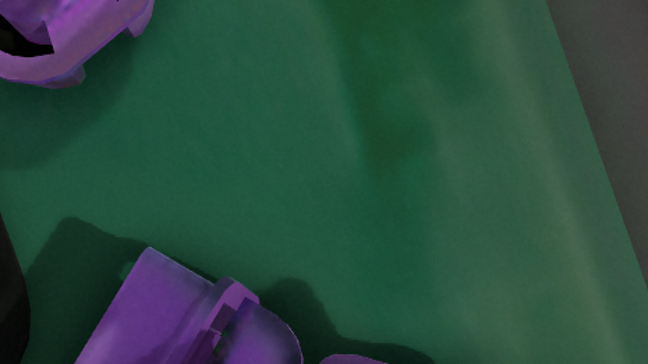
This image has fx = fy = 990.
Camera-to-surface at column 579, row 135 range?
Answer:
138 mm.
Could you estimate how far the surface at column 296, row 94 is from the camera?
Answer:
138 mm.
Estimate the distance from the camera to the surface at column 488, row 34.
Answer:
140 mm.
How much distance separates the camera from the surface at column 240, row 300?
Answer:
123 mm.
Please report the distance between the lens and the surface at column 187, row 39.
Answer:
139 mm.
What's the distance between the surface at column 488, row 34 and the surface at column 311, row 331?
Answer:
48 mm.
If I'm looking through this camera, how far away is the surface at column 321, row 63?
Answer:
139 mm.
From the camera, how far is the surface at column 311, row 331?
Answer:
134 mm.
